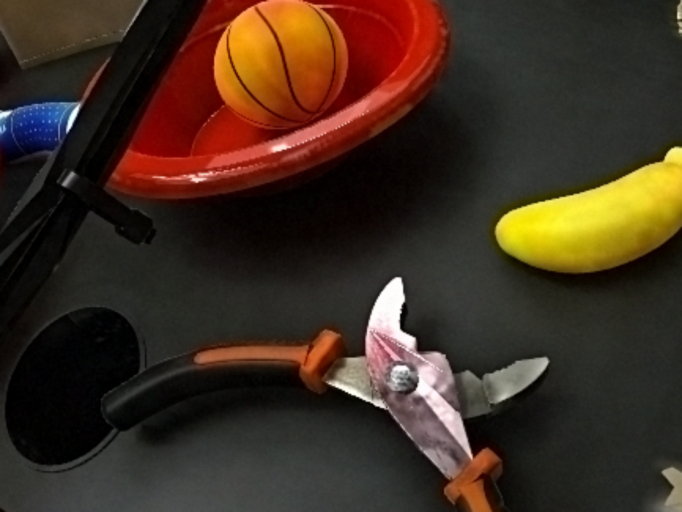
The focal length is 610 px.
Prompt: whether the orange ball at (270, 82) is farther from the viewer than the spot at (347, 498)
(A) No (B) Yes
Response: B

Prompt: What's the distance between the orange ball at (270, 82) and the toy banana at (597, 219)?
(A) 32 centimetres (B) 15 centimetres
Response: B

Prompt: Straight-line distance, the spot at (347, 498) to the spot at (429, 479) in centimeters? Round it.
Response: 3 centimetres

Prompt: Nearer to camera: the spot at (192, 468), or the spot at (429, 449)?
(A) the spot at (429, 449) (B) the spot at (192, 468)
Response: A

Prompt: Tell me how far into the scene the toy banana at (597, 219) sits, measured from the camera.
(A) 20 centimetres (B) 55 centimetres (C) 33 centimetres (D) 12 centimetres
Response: A

